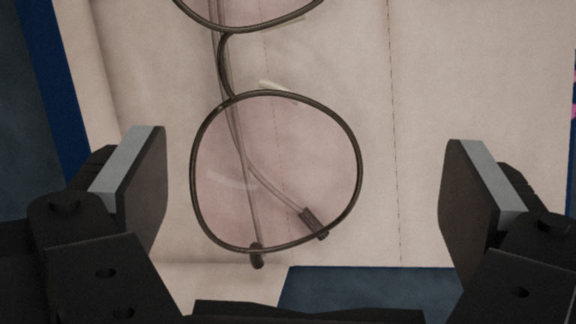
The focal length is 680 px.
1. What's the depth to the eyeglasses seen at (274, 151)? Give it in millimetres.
193 millimetres
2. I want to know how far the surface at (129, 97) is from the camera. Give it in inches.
8.7 inches
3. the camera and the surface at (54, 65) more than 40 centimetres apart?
no
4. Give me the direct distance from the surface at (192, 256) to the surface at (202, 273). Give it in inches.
0.3 inches
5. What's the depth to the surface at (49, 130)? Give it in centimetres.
23.4 centimetres
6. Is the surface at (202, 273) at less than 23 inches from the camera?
yes
